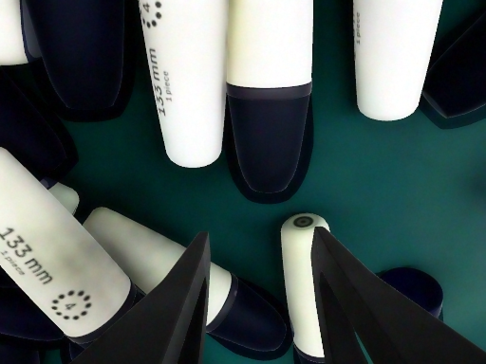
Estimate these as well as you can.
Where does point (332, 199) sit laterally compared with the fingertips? Right by 1.8 inches.
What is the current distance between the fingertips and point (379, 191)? 4.4 inches.
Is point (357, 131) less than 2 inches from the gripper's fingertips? No.
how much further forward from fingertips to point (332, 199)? 3.0 inches.
